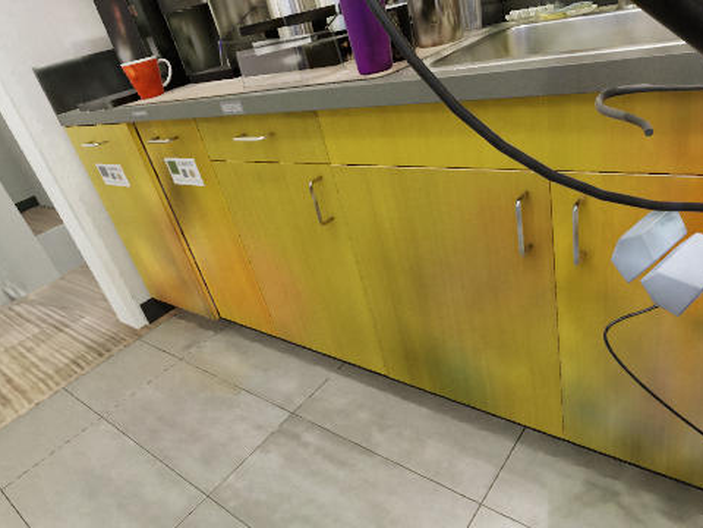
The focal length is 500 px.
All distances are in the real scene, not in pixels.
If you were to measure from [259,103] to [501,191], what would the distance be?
54.9 cm

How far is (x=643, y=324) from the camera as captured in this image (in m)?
0.77

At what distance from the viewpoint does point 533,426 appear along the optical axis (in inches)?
41.25

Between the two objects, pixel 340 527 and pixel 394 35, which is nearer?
pixel 394 35

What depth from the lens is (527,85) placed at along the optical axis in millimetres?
677

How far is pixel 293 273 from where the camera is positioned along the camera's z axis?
1.36 metres

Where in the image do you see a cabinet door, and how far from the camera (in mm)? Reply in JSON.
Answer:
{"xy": [423, 242], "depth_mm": 985}

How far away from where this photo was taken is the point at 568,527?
3.153 ft

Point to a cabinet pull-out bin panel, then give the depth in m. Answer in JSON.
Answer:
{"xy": [230, 280], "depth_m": 1.618}

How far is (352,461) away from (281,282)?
1.681 feet

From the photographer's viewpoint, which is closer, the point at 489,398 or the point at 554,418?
the point at 554,418

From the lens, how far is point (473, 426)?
123.8 cm

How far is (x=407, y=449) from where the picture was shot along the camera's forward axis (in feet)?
4.03

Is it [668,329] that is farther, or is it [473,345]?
[473,345]

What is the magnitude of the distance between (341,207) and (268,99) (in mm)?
268

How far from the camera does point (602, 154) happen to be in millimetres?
679

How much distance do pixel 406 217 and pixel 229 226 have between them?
65.3 cm

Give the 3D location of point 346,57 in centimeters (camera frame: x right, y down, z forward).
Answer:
(-1.1, -48.9, 118.7)

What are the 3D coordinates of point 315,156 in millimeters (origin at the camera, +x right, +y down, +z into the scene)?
(-75, -229, 1065)
